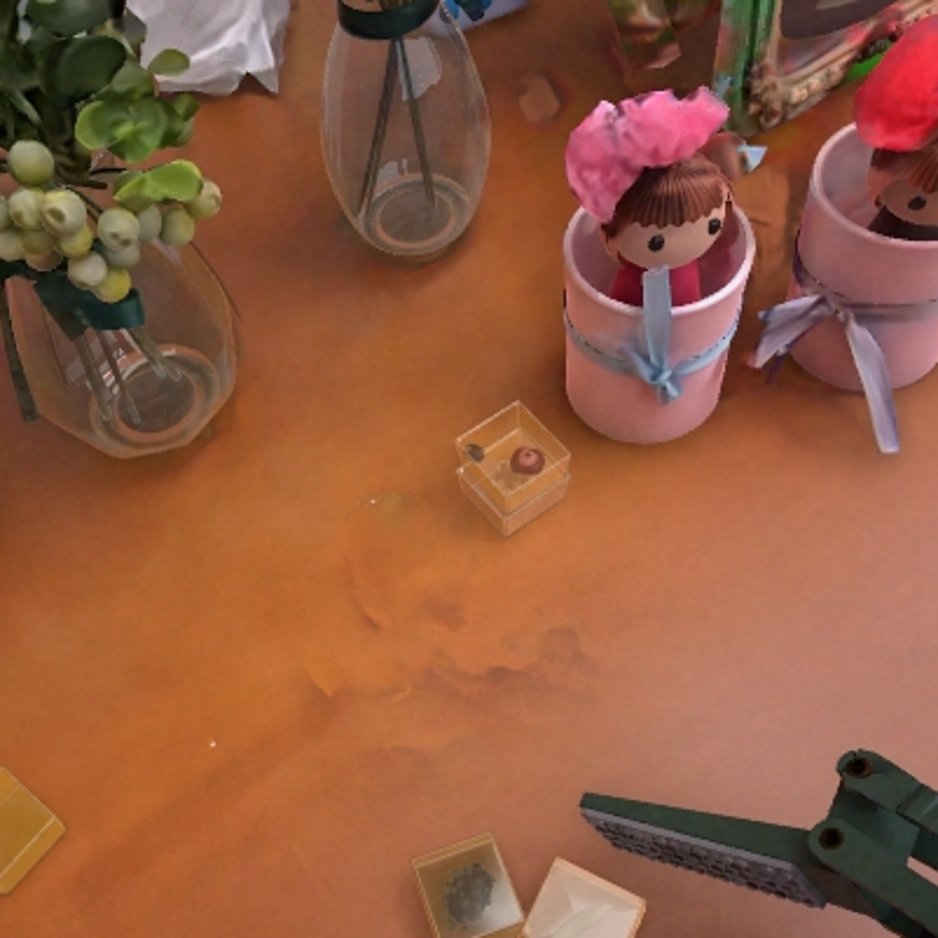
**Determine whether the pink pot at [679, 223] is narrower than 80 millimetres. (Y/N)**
Y

